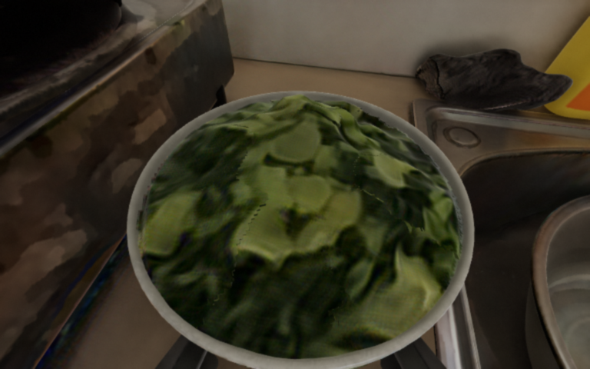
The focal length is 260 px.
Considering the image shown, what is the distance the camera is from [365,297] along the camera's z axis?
91 millimetres

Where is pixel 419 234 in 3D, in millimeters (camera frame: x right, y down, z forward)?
(49, 19, 103)

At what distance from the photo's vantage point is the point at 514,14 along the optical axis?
27.6 cm

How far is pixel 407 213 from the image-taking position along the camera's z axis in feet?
0.327

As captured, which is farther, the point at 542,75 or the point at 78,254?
the point at 542,75

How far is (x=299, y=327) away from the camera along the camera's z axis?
91 mm

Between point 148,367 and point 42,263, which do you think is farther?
point 148,367

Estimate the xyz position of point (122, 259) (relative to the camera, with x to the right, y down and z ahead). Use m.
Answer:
(-0.118, 0.051, 0.179)

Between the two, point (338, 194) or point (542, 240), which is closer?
point (338, 194)

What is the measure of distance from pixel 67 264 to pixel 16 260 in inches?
0.90

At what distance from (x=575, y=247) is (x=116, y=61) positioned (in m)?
0.489

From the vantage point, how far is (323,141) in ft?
0.378

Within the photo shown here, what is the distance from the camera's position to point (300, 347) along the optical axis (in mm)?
87

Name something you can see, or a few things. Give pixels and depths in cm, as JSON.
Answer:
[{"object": "chopped greens", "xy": [274, 159], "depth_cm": 10.6}]

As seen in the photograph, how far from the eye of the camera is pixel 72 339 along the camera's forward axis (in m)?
0.148

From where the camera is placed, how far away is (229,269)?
0.091m

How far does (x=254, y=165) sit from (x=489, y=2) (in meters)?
0.332

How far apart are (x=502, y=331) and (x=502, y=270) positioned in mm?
81
